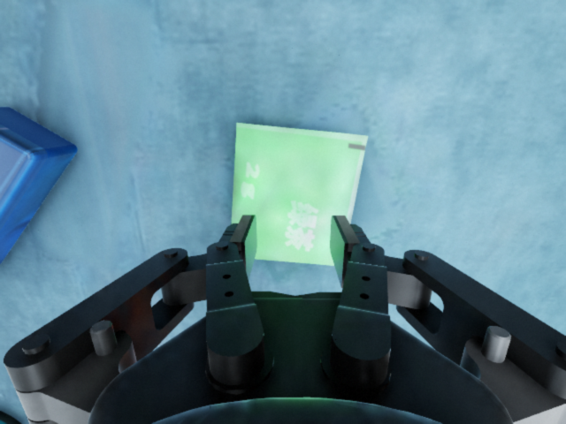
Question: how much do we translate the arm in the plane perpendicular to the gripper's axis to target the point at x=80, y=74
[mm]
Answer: Left: 136 millimeters and up: 84 millimeters.

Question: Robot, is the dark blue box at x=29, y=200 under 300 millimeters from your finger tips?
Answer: Yes.

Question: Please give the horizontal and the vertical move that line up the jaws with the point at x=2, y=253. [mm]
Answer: Left: 219 millimeters and down: 39 millimeters.

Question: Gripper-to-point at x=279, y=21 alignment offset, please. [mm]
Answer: Left: 10 millimeters and up: 113 millimeters.

